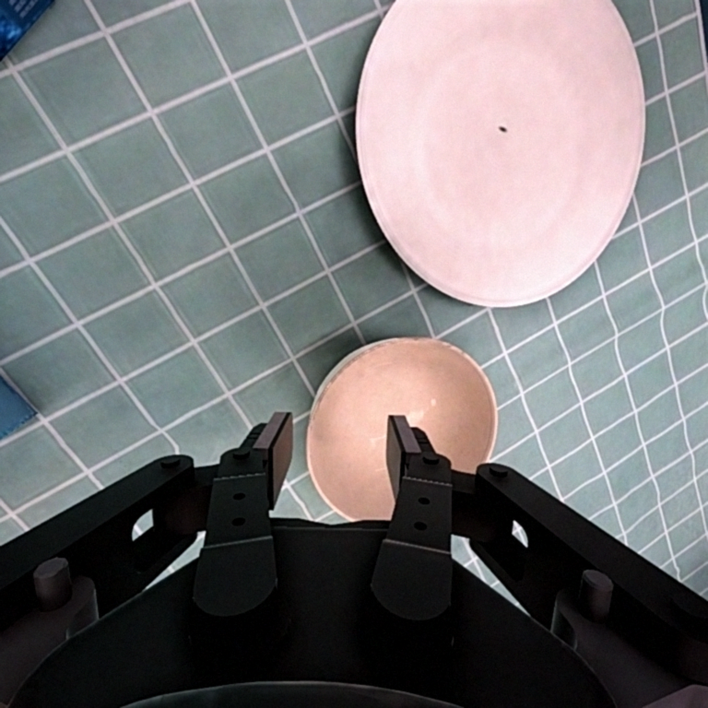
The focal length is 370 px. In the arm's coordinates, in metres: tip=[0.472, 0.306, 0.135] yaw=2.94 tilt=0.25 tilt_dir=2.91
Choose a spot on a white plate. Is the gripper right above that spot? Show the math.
White plate: pixel (469, 96)
Where the gripper would land: (320, 402)
Offset right in the picture ≈ 0.099 m
Offset up in the picture ≈ 0.178 m
Picture right, in the arm's axes = (cos(yaw), sin(yaw)) = (cos(2.94), sin(2.94)) = (-0.980, 0.200)
Picture up, in the arm's axes = (-sin(yaw), cos(yaw)) = (-0.200, -0.980)
Move = offset right · picture right + offset up · picture up = 0.099 · (-0.980, 0.200) + 0.178 · (-0.200, -0.980) = (-0.133, -0.155) m
Target = tip + move = (0.472, 0.306) + (-0.133, -0.155) = (0.339, 0.151) m
Length of the move = √((-0.133)² + (-0.155)²) = 0.204 m
Lined up (within 0.02 m)? 0.204 ≥ 0.02, so no
